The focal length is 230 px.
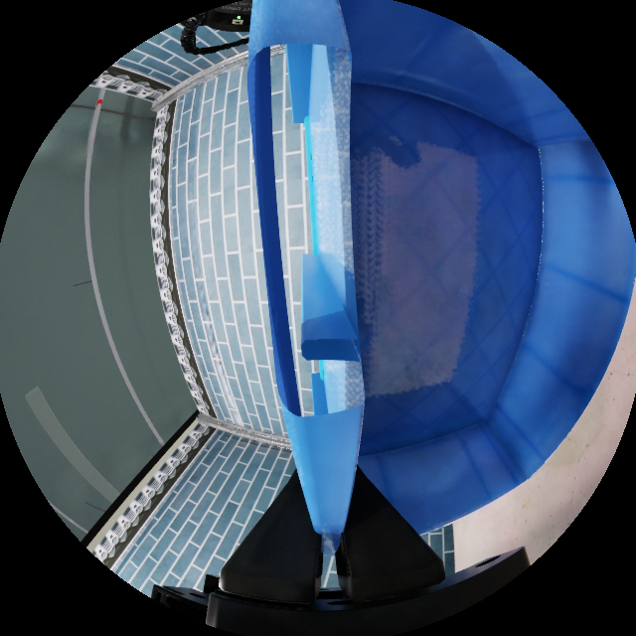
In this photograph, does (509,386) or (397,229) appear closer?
(397,229)

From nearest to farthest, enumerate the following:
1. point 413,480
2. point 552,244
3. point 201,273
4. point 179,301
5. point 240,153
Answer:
point 552,244 < point 413,480 < point 240,153 < point 201,273 < point 179,301

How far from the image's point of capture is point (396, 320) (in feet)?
0.256

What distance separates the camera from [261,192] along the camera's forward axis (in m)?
0.016

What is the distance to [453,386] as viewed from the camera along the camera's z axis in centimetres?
9.6

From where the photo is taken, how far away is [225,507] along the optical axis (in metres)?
0.448

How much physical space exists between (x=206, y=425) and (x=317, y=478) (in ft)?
3.153

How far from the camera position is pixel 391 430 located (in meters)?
0.104

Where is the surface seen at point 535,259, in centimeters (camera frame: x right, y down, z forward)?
(10.9, -2.9, 7.3)

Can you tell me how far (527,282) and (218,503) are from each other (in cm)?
78.7

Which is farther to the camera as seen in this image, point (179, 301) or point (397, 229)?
point (179, 301)

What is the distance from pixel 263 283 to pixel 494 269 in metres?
0.485

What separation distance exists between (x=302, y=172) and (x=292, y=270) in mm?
218

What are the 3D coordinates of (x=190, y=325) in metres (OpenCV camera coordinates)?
(-0.393, 0.023, 0.617)

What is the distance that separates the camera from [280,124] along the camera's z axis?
1.201 ft

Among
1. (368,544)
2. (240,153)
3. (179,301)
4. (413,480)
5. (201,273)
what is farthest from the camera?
(179,301)

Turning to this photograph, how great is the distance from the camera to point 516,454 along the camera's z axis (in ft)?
0.272

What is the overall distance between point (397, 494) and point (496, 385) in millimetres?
85

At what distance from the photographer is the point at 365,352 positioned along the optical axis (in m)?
0.082

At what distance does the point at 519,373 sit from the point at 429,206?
0.363 ft

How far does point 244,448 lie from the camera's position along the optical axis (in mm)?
675

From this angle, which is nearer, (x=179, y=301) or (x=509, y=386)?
(x=509, y=386)

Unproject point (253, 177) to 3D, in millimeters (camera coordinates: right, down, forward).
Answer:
(-144, -316, 424)
